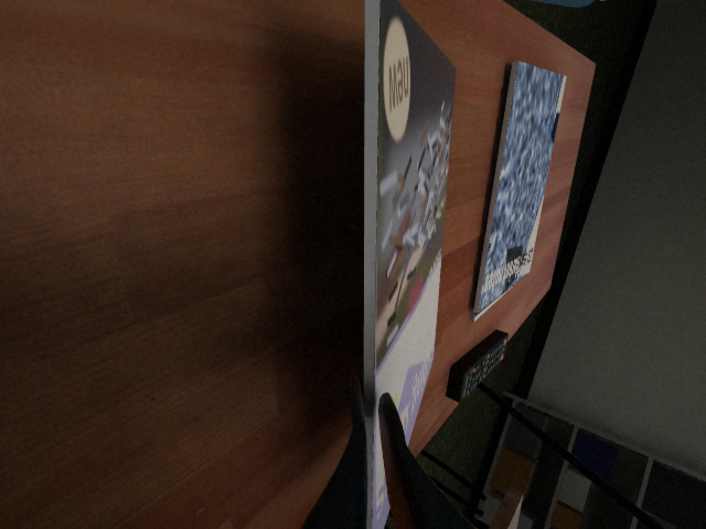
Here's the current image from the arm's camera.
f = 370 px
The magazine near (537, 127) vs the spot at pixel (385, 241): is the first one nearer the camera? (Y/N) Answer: N.
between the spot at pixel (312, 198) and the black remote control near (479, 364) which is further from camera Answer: The black remote control near (479, 364).
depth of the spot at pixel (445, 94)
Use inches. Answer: 9.4 in.
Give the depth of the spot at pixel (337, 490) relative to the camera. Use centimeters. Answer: 9.9 cm.
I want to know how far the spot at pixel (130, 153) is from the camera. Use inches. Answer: 5.0 in.
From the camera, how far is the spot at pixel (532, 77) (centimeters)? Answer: 38.7 cm.
